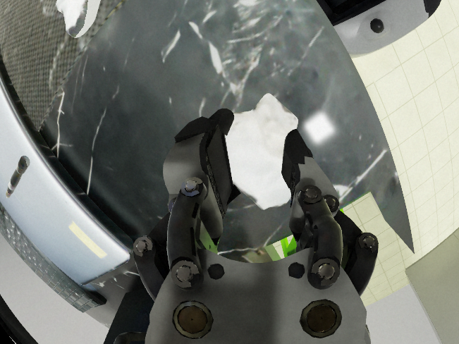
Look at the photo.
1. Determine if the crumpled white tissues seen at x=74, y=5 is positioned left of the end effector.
Yes.
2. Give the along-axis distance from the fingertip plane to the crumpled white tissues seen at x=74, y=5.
Measured along the approach axis, the fingertips are short of the crumpled white tissues seen at x=74, y=5 by 2.3 inches.
